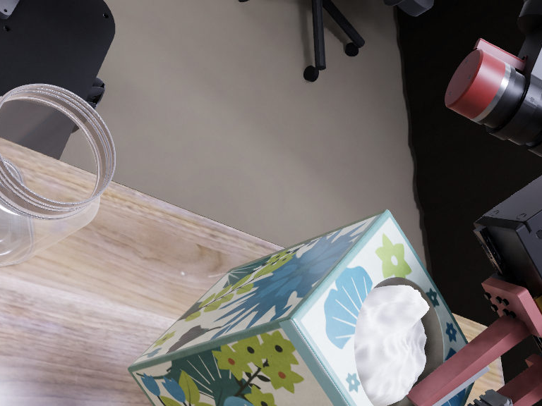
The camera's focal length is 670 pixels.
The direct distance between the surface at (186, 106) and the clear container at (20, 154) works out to 146 cm.
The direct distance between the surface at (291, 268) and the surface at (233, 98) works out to 179 cm.
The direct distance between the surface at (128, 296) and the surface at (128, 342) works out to 4 cm.
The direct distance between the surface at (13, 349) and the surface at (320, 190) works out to 184 cm.
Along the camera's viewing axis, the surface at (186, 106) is 196 cm out.
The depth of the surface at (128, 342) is 55 cm.
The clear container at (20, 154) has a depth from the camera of 52 cm.
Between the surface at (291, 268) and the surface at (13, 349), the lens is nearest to the surface at (291, 268).
